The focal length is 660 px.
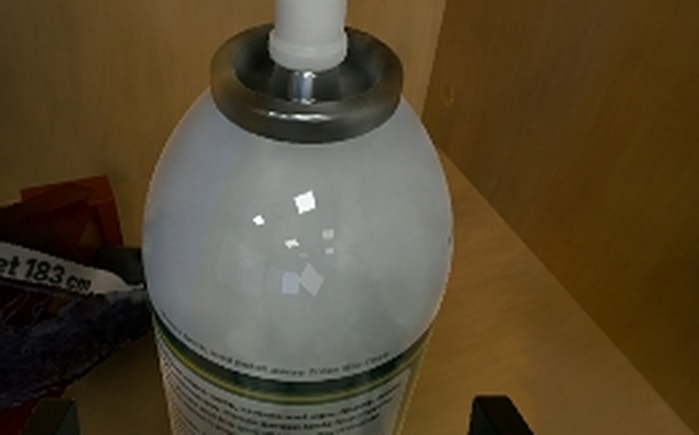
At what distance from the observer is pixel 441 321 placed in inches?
12.43

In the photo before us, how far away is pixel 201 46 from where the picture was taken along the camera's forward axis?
0.347m

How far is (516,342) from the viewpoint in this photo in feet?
1.019

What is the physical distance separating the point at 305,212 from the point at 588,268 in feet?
0.821

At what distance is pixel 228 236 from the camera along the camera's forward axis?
107 millimetres

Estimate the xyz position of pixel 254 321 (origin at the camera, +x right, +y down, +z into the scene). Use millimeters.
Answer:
(-17, 18, 110)

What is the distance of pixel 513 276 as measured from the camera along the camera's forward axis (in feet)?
1.133

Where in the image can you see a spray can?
(268, 420)

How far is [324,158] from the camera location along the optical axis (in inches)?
4.19

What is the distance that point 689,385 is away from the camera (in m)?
0.281

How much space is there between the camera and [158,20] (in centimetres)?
32.9

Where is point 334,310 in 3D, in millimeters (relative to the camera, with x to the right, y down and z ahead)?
(-3, 16, 111)
